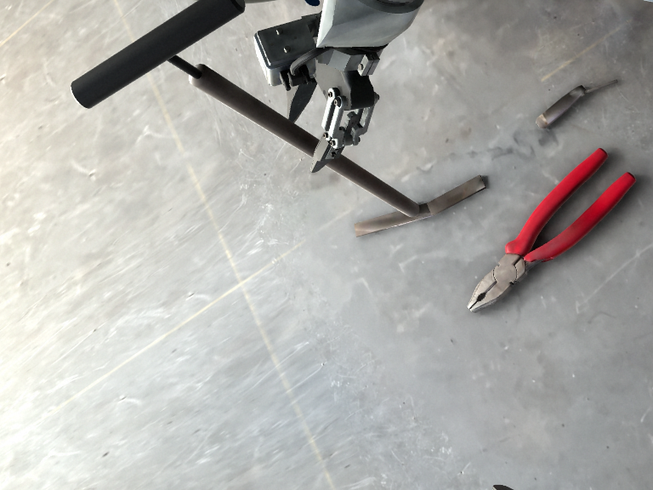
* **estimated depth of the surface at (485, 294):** 41 in.
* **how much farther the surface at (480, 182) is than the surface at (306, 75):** 14 in.
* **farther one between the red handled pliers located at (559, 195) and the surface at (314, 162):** The red handled pliers located at (559, 195).
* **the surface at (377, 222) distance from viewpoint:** 45 in.
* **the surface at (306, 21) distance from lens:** 29 in.
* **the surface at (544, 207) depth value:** 40 in.
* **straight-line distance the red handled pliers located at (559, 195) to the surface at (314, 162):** 13 in.
